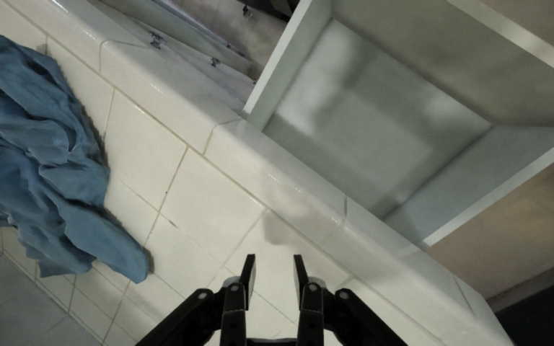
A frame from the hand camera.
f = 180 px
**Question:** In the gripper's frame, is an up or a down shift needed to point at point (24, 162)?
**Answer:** up

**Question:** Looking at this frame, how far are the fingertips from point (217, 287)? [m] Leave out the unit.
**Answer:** 0.14

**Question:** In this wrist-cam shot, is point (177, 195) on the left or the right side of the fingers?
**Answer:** left

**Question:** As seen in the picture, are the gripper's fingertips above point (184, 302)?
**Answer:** yes

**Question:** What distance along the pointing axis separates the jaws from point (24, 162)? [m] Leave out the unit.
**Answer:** 0.11

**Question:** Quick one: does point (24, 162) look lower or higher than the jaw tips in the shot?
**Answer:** higher

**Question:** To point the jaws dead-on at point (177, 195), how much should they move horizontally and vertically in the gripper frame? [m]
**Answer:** 0.12 to the left and 0.05 up

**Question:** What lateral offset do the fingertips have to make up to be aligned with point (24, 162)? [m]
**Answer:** 0.36 to the left

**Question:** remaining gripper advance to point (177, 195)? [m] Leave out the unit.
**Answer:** 0.07

